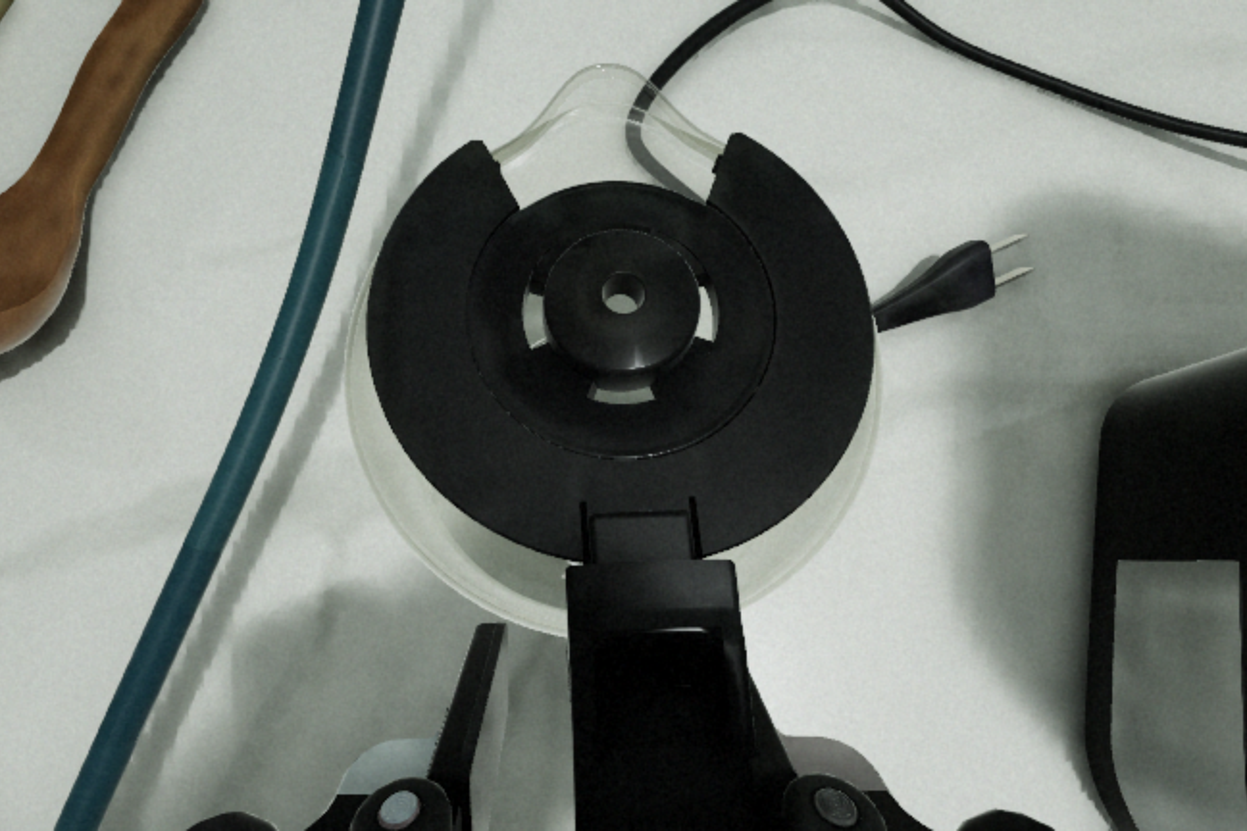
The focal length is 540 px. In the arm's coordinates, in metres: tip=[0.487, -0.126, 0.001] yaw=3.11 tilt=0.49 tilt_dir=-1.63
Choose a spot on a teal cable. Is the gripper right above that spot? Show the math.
Teal cable: at (241, 470)
Where the gripper would land: (593, 637)
Offset right in the picture ≈ -0.084 m
Offset up in the picture ≈ 0.041 m
Picture right, in the arm's axes = (cos(yaw), sin(yaw)) = (cos(3.11), sin(3.11)) = (-1.000, 0.032)
Picture up, in the arm's axes = (-sin(yaw), cos(yaw)) = (-0.032, -1.000)
Move = offset right × picture right + offset up × picture up = -0.084 × (-1.000, 0.032) + 0.041 × (-0.032, -1.000) = (0.083, -0.044) m
New position = tip + move = (0.487, -0.126) + (0.083, -0.044) = (0.570, -0.170) m
Length of the move = √(0.083² + (-0.044)²) = 0.094 m
Lined up (within 0.02 m)? 0.094 ≥ 0.02, so no
